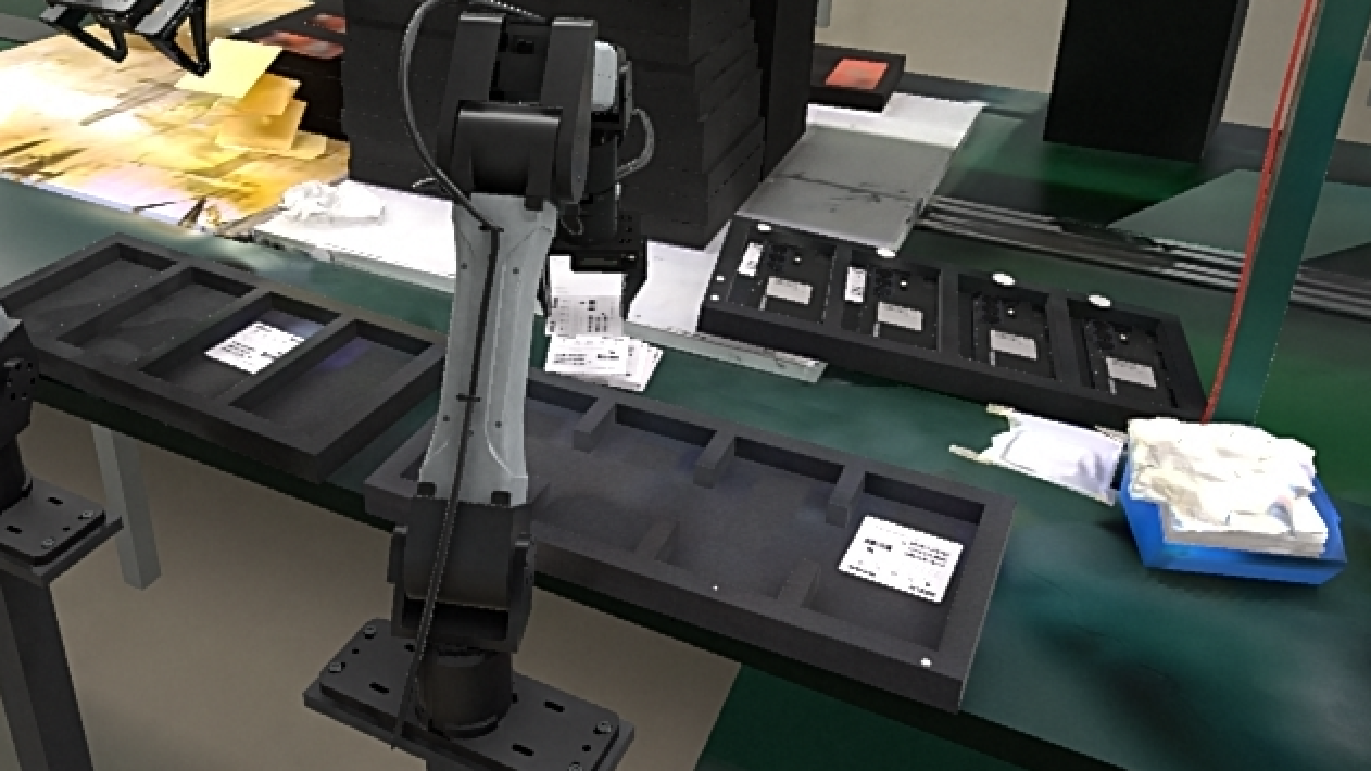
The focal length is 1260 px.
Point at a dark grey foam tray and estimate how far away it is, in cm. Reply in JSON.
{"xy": [774, 500], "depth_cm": 104.9}
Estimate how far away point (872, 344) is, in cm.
120.6
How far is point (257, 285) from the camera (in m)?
1.33
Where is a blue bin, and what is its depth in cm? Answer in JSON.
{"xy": [1317, 572], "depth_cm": 94.9}
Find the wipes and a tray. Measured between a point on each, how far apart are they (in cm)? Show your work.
Wipes: pixel (1250, 478), depth ≈ 98.9 cm
Tray: pixel (1007, 387), depth ≈ 118.7 cm
Difference in the image plane ≈ 13.5 cm
Depth difference = 118.7 − 98.9 = 19.8 cm
Straight-line distance = √(difference in the image plane² + depth difference²) = √(13.5² + 19.8²) = 24.0 cm
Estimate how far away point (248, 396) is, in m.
1.15
